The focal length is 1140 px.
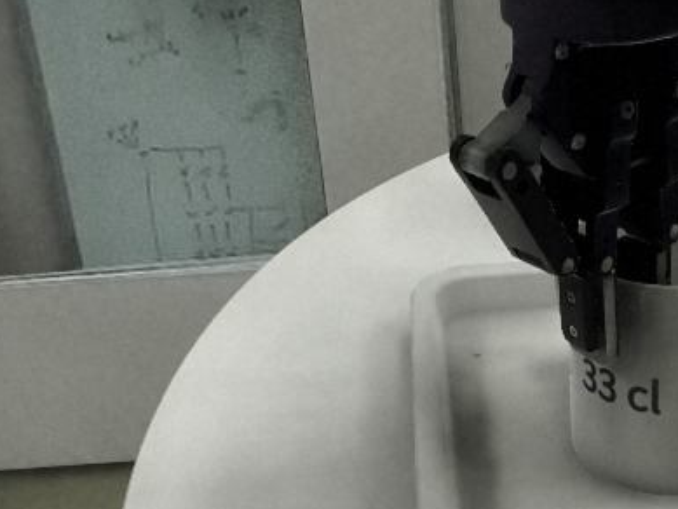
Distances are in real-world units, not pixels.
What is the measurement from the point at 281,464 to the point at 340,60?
3.304 ft

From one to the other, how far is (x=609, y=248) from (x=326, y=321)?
0.254 meters

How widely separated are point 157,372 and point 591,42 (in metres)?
1.410

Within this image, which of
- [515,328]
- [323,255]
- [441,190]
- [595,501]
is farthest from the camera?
[441,190]

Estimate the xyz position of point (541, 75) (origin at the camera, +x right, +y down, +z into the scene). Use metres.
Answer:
(0.065, -0.058, 0.362)

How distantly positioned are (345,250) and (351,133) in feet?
2.690

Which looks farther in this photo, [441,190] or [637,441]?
[441,190]

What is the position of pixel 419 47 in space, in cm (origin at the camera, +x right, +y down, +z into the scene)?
(10.3, -26.6, 145.1)

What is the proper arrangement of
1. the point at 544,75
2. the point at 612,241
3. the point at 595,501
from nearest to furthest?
the point at 544,75 < the point at 612,241 < the point at 595,501

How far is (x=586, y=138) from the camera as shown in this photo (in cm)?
37.9

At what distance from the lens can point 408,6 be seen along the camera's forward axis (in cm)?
142.7

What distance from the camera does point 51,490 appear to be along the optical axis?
5.731 feet

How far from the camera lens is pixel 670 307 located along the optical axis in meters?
0.418

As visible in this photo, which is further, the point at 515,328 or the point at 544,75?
the point at 515,328

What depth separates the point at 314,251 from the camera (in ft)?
2.312

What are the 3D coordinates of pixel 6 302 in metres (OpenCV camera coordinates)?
(-0.473, 0.068, 1.653)

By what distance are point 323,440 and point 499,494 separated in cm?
9.4

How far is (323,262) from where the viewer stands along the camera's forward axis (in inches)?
27.19

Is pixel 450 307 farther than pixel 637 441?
Yes

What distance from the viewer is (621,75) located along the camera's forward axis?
0.376 m

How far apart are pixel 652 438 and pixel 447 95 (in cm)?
118.1

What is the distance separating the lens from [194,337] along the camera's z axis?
1664mm

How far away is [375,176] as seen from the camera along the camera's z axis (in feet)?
5.033
